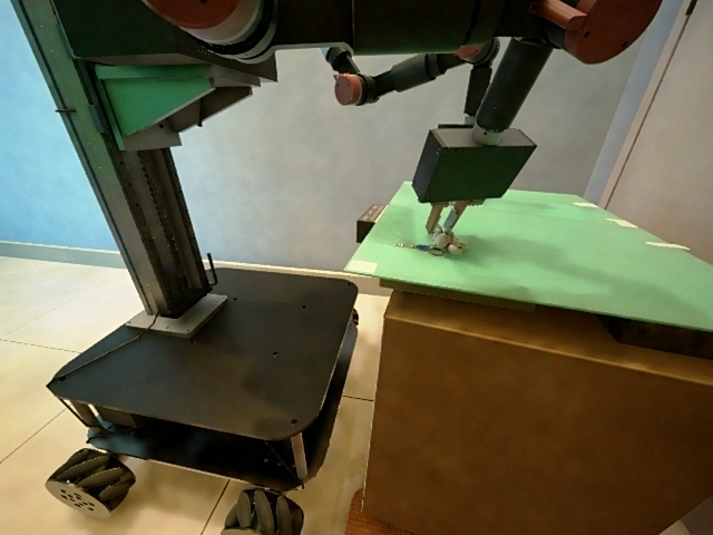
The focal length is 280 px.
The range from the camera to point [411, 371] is 15 in.
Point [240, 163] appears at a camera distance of 49 in.
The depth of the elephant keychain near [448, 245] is 16 in.
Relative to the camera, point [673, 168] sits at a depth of 28 in.
